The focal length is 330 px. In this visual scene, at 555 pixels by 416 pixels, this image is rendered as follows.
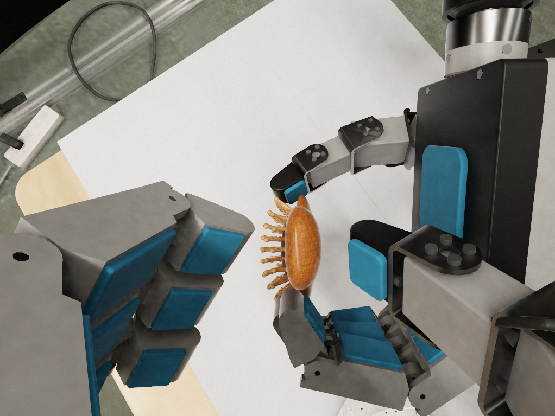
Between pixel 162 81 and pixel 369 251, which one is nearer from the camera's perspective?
pixel 369 251

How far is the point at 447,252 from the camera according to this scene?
111 millimetres

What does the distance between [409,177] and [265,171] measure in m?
0.187

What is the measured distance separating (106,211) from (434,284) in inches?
4.00

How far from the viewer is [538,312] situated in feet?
0.255

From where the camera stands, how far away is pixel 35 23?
1.188 m

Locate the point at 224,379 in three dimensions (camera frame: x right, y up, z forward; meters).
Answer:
(-0.063, -0.204, 0.413)

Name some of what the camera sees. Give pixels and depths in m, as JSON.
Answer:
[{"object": "brown wooden hairbrush", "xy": [298, 271], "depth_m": 0.111}, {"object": "white power strip", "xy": [35, 143], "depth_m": 1.106}]

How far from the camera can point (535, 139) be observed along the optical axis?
13.9 cm

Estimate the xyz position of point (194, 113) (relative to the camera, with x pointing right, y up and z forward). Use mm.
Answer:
(-113, 131, 457)

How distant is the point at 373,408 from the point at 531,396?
0.278m

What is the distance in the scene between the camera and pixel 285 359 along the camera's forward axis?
0.409m

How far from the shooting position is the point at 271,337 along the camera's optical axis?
41.3 centimetres

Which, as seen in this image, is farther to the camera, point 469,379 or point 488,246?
point 469,379

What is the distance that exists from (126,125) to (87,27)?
0.990m

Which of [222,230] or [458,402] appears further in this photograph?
[458,402]

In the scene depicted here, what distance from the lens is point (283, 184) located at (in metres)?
0.254

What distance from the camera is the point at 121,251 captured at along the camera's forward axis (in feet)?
0.297
